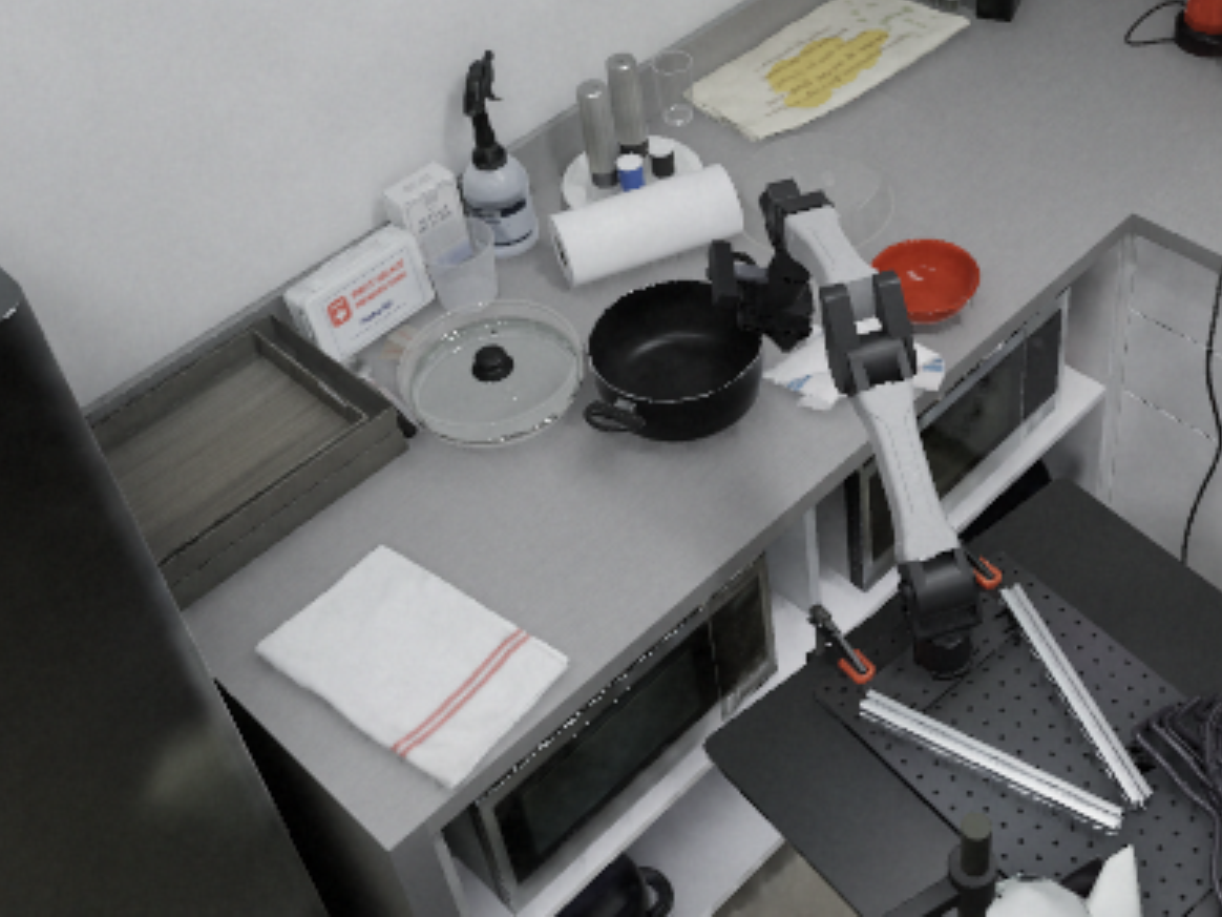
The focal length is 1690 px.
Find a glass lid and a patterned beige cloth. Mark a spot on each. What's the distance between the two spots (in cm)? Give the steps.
Glass lid: pixel (521, 392), depth ≈ 230.4 cm
Patterned beige cloth: pixel (899, 36), depth ≈ 303.1 cm
Offset across the image ≈ 81.6 cm
Depth offset = 303.1 - 230.4 = 72.7 cm
Distance = √(offset across the image² + depth offset²) = √(81.6² + 72.7²) = 109.3 cm
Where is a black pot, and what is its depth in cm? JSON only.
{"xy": [650, 389], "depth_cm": 241.6}
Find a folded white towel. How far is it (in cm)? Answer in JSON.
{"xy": [411, 666], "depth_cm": 206.8}
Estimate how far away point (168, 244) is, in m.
2.302
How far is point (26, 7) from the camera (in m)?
2.006
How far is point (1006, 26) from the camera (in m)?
3.059
